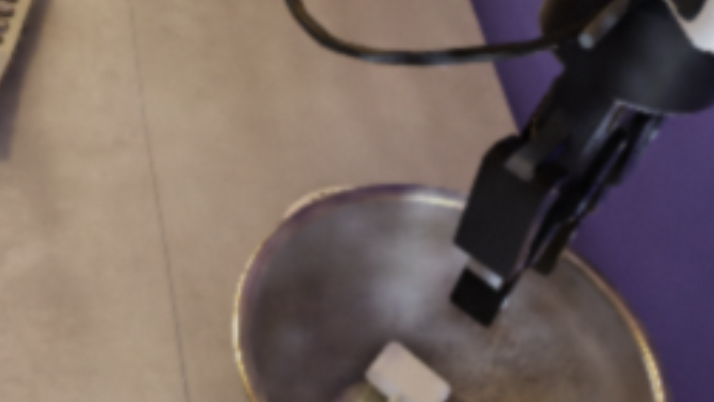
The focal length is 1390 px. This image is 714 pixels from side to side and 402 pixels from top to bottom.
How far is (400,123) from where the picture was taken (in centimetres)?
80.6

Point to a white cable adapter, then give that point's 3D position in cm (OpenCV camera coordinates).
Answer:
(412, 392), at (2.6, 9.0, 65.7)

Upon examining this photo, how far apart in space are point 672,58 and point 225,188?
299 millimetres

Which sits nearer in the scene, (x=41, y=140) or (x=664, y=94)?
(x=664, y=94)

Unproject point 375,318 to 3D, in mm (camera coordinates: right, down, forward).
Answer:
(9, 57, 681)

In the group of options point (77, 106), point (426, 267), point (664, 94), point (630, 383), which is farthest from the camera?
point (77, 106)

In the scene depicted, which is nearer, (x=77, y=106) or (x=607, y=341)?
(x=607, y=341)

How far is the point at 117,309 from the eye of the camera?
65.9 centimetres

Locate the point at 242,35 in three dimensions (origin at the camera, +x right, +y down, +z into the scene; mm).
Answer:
(-67, -97, 817)

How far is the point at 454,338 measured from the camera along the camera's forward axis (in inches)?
27.11

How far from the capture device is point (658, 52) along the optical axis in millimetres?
495

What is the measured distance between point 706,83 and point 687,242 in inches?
8.68

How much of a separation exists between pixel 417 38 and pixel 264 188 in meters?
0.174

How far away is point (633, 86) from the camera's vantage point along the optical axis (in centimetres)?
50.4

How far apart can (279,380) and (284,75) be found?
0.746 feet

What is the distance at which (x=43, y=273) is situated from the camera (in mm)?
660

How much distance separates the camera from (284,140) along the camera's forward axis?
0.769 m

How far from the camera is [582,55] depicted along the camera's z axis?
508mm
